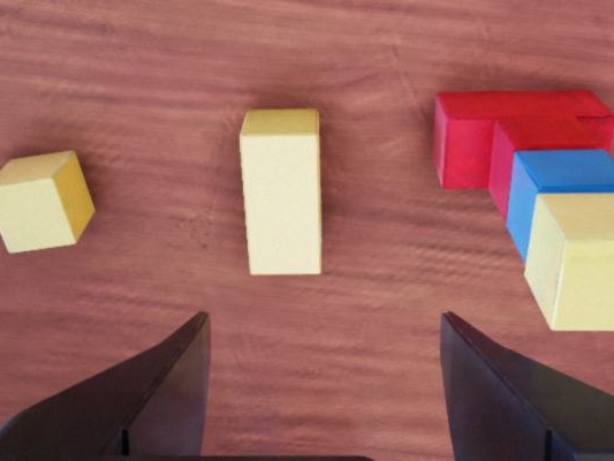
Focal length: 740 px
Question: I need to know which of point (x=237, y=446) and the red cube seen at (x=506, y=135) is farther from the camera.
(a) point (x=237, y=446) (b) the red cube seen at (x=506, y=135)
Answer: a

Question: For this image, determine the depth of the red rectangular block seen at (x=453, y=127).
(a) 52.3 cm (b) 26.9 cm
Answer: b

Question: Looking at this photo, what's the depth of the yellow cube seen at (x=44, y=189)?
(a) 51.6 cm (b) 28.5 cm (c) 93.4 cm (d) 169.3 cm
Answer: b

Question: Judging by depth only, is the yellow rectangular block seen at (x=277, y=174) nearer to the viewer than the blue cube seen at (x=592, y=167)?
(a) No (b) Yes
Answer: a

Question: how far away is point (x=316, y=271) from the camera in this shot
(a) 19.1 cm (b) 30.0 cm
Answer: b

Question: Estimate how far from the lens point (x=35, y=89) is.
(a) 286.7 cm (b) 29.6 cm (c) 63.1 cm (d) 134.5 cm
Answer: b

